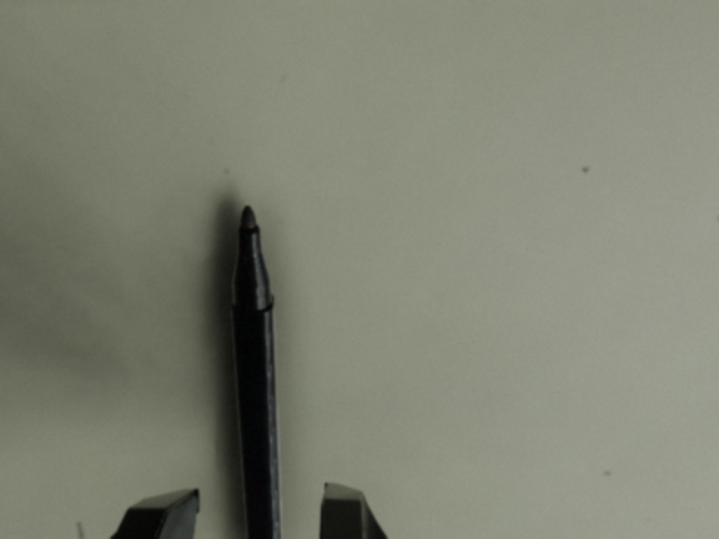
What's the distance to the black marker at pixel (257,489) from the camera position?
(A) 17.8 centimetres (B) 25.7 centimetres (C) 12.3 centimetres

(A) 17.8 centimetres

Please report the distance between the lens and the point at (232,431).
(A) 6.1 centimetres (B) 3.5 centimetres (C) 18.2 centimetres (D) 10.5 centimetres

(C) 18.2 centimetres

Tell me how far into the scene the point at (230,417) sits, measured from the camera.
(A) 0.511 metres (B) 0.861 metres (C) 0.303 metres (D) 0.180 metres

(D) 0.180 metres

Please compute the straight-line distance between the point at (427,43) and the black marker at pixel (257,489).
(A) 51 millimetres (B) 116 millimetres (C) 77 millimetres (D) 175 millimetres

(B) 116 millimetres

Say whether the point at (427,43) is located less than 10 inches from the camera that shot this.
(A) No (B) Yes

(B) Yes

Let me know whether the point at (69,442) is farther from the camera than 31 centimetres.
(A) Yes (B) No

(B) No

